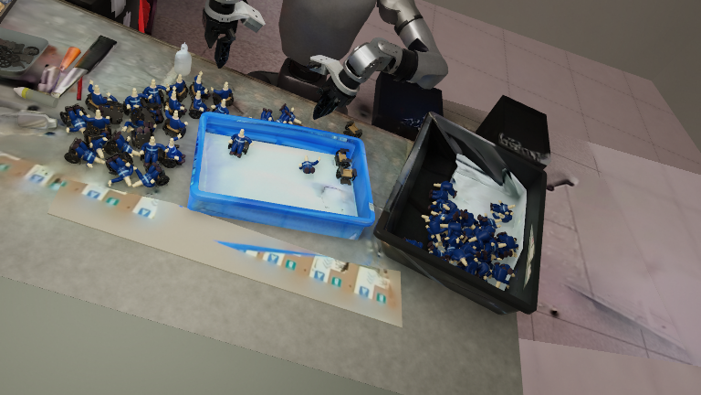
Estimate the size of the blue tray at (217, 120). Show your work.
Actual span: about 36.9 cm
Edges: (193, 160), (371, 190)
Span in pixels = sqrt((371 - 193)^2 + (190 - 160)^2) = 181 px
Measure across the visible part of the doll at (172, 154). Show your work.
Actual span: about 5.5 cm
Edges: (169, 139), (175, 166)
Span in pixels = sqrt((175 - 169)^2 + (166 - 139)^2) = 28 px
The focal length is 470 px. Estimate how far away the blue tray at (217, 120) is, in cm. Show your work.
Distance from the camera = focal length * actual span / span in pixels = 470 * 36.9 / 181 = 95.8 cm
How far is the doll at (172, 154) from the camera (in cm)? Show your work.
Distance from the camera = focal length * actual span / span in pixels = 470 * 5.5 / 28 = 92.3 cm
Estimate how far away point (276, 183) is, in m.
1.010
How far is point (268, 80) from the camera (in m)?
1.340
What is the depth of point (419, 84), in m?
1.060
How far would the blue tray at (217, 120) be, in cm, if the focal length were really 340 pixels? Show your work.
Distance from the camera = focal length * actual span / span in pixels = 340 * 36.9 / 181 = 69.3 cm
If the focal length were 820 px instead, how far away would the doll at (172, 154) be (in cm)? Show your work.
Distance from the camera = focal length * actual span / span in pixels = 820 * 5.5 / 28 = 161.1 cm
